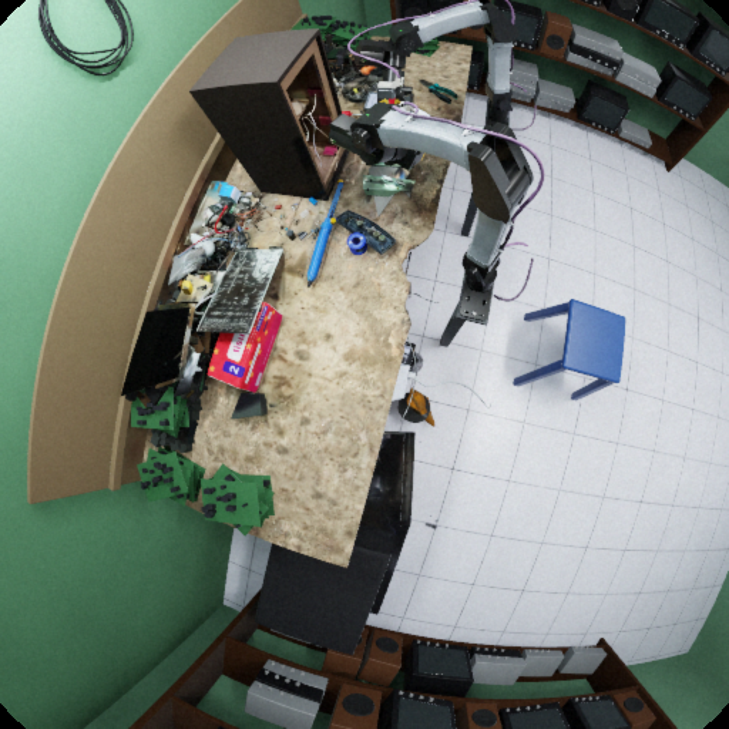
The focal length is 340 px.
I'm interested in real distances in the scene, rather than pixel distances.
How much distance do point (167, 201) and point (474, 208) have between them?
127.3cm

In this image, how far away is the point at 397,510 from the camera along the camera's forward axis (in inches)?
56.44

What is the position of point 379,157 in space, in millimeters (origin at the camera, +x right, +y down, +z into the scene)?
(28, -387, 560)

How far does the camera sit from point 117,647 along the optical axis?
71.2 cm

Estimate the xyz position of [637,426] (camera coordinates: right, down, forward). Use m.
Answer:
(1.512, 0.343, 1.461)

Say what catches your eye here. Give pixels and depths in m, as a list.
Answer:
- open wooden speaker box (252,76): 0.474 m
- flat black panel (163,332): 0.733 m
- large black circuit board (242,305): 0.761 m
- red package (239,358): 0.768 m
- dark grey block (255,406): 0.807 m

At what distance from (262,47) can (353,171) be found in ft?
1.53

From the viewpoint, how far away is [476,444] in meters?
1.58

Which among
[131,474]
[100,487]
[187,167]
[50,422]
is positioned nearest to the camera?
[50,422]

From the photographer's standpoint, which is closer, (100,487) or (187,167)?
(100,487)

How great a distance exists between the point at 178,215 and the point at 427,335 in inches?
48.60

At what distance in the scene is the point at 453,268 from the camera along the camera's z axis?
169.2 cm

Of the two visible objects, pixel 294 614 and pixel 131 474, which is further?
pixel 294 614

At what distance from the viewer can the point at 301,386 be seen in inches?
33.18

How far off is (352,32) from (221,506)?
1606 millimetres

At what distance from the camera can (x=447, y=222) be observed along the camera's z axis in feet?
5.66

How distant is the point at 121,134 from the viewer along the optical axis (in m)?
0.53

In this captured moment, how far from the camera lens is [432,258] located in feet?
5.62
